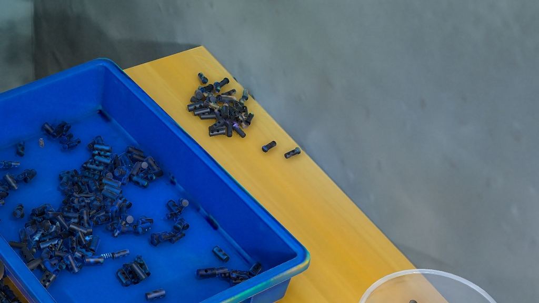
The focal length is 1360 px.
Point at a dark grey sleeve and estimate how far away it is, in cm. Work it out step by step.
Location: (155, 293)
Edges: (145, 297), (165, 291)
Apparent span = √((165 − 145)² + (297 − 291)²) = 21 px
Physical span ≈ 2.0 cm
Depth = focal length × physical span / apparent span = 1360 × 2.0 / 21 = 129.5 cm
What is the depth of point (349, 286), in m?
1.35
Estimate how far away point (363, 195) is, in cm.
142.1
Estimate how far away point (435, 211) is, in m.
1.32
